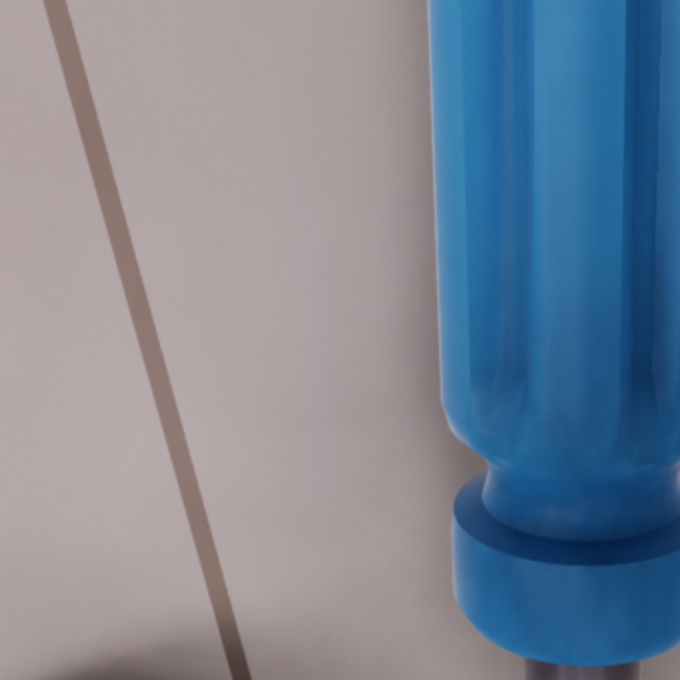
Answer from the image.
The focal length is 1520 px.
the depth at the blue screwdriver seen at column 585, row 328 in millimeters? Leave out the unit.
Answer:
121
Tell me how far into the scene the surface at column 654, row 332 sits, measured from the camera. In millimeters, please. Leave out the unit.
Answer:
125
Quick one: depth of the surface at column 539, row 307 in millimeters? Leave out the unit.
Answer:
121
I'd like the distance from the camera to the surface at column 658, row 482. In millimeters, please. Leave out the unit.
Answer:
131
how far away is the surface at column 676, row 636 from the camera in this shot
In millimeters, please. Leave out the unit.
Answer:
133
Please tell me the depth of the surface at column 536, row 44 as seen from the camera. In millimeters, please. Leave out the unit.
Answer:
115
